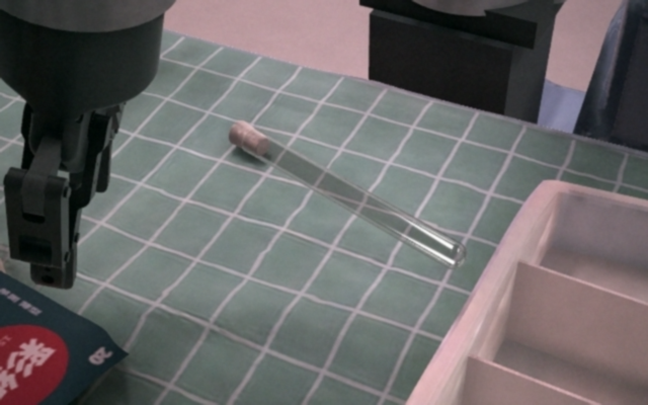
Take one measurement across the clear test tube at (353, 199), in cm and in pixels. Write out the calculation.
True size ≈ 1.9 cm
Endpoints: (348, 210), (361, 187)
Size in pixels = sqrt((361 - 348)^2 + (210 - 187)^2) = 26 px
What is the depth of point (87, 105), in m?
0.389
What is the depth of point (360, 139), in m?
0.696
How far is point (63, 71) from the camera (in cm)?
37.4
